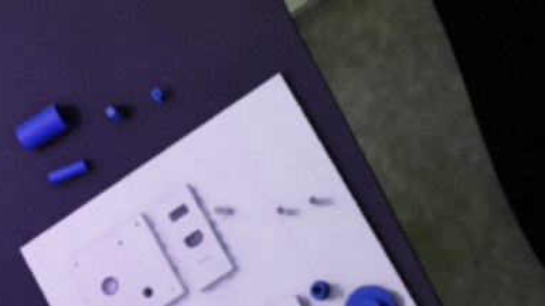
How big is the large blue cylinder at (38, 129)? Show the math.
True span ≈ 6.6 cm
Edge pixels: (20, 141), (66, 112)
Apparent span = sqrt((66 - 20)^2 + (141 - 112)^2) = 54 px
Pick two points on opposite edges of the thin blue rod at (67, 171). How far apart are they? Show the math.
True span ≈ 5.2 cm
Edge pixels: (49, 179), (89, 163)
Apparent span = sqrt((89 - 49)^2 + (179 - 163)^2) = 43 px
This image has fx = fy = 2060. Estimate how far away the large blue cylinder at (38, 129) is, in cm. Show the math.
Depth = focal length * true span / apparent span = 2060 * 6.6 / 54 = 251.8 cm
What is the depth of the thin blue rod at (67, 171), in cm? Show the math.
Depth = focal length * true span / apparent span = 2060 * 5.2 / 43 = 249.1 cm
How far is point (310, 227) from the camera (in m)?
2.352
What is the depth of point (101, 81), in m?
2.466
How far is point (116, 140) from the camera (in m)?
2.454
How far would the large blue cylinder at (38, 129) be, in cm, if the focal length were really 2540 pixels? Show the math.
Depth = focal length * true span / apparent span = 2540 * 6.6 / 54 = 310.4 cm
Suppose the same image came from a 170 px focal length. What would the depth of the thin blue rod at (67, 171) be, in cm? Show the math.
Depth = focal length * true span / apparent span = 170 * 5.2 / 43 = 20.6 cm
